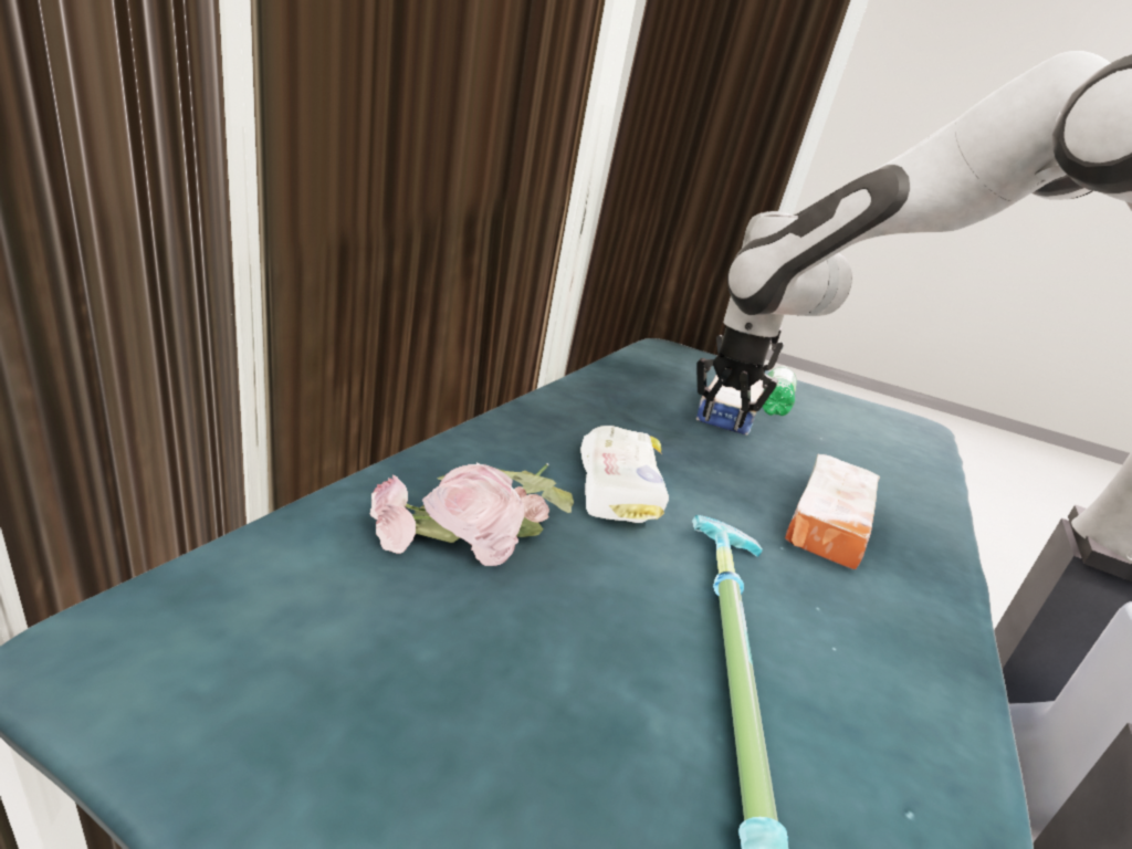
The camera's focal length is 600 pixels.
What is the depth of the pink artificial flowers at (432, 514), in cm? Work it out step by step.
Physical size ≈ 18.4 cm
Edges: (370, 514), (547, 514)
Size in pixels = 547 - 370 = 177 px
Depth = focal length × physical size / size in pixels = 600 × 18.4 / 177 = 62.4 cm
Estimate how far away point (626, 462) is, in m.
0.775
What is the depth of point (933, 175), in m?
0.640
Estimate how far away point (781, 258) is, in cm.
76.5
